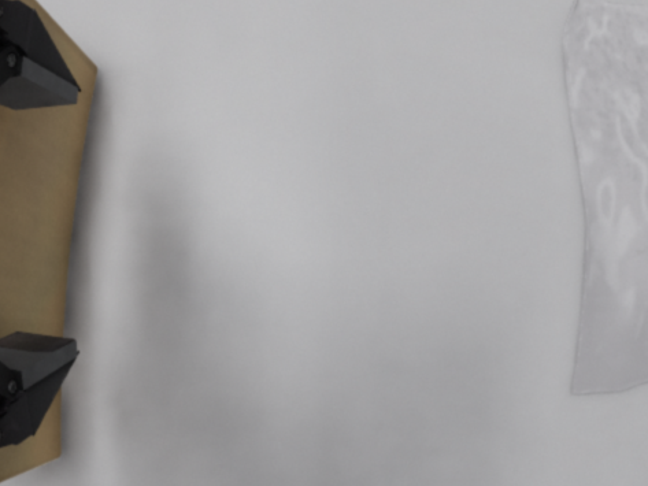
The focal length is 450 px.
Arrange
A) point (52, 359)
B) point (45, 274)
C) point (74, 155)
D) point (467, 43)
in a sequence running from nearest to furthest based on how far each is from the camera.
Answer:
1. point (52, 359)
2. point (45, 274)
3. point (74, 155)
4. point (467, 43)

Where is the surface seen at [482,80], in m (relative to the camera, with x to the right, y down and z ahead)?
(0.085, -0.083, 0.215)

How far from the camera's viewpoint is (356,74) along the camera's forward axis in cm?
21.5

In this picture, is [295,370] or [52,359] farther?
[295,370]

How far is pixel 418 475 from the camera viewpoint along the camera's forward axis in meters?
0.180

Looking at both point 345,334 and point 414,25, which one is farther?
point 414,25

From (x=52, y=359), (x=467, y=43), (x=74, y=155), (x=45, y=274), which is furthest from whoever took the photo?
(x=467, y=43)

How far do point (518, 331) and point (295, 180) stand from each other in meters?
0.126

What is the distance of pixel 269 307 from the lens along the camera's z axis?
0.637 feet

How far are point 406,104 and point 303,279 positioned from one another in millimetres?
99

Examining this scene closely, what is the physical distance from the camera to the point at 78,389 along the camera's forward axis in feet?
0.609

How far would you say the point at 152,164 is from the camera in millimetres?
206

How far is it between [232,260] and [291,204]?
37mm

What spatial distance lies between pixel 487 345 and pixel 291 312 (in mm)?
90

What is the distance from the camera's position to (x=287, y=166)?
0.675ft

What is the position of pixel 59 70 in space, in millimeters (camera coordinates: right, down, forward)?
(-83, -55, 117)

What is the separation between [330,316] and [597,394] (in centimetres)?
14.1

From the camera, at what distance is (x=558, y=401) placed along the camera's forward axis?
7.31 inches

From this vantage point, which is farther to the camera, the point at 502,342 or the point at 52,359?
the point at 502,342

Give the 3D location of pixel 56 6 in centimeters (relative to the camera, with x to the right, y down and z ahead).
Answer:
(-17.2, -15.7, 22.8)

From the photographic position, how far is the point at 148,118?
21.1 centimetres

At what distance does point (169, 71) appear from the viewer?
21.6 centimetres

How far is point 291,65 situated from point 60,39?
118mm
